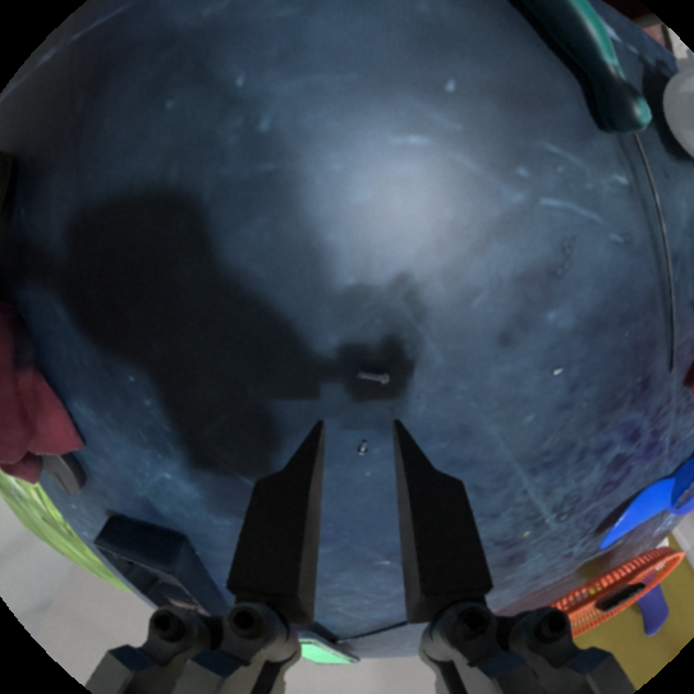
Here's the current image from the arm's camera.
[request] How far is the black plastic box at pixel (155,551) from the orange fan grille at pixel (609,577), in inches? Tell me briefly.
[reply] About 20 inches apart.
[request] Could you work out the distance between pixel (404,459) and pixel (329,646), in inches? Tell me briefly.
[reply] Close to 14 inches.
[request] What is the distance between the camera and the orange fan grille at pixel (609,577), in inches? Tell me briefly.
[reply] Around 8 inches.
[request] Need depth of the black plastic box at pixel (155,551) from the camera. Measure in inches. Tell me briefly.
[reply] Close to 6 inches.
[request] Is pixel (396,422) more in the foreground than pixel (473,583)? Yes or no?
[reply] No.
[request] the depth at pixel (74,439), in inches? Tell me briefly.
[reply] Around 5 inches.
[request] How far away from the viewer does pixel (404,459) sit, in inches? Tell me briefly.
[reply] Roughly 3 inches.
